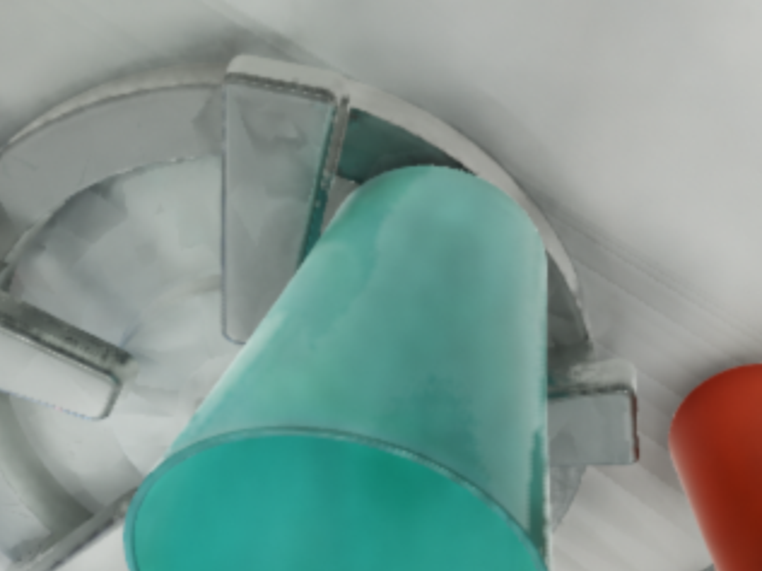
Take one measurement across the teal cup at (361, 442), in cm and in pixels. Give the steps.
Physical size ≈ 4.3 cm
Opposite edges: (168, 447), (547, 439)
Apparent size = √((547 - 168)² + (447 - 439)²) = 379 px
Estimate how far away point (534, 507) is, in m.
0.097
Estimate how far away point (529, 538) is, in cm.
9.2
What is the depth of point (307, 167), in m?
0.135
